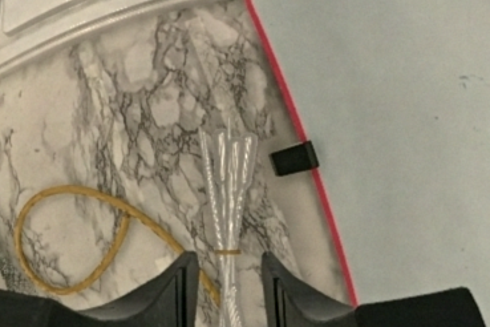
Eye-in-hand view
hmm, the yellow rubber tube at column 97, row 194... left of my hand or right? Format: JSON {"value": "left"}
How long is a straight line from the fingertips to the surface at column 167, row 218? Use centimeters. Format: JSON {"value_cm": 8.9}
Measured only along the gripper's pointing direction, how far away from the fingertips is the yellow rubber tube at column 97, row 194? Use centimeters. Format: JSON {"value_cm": 6.5}
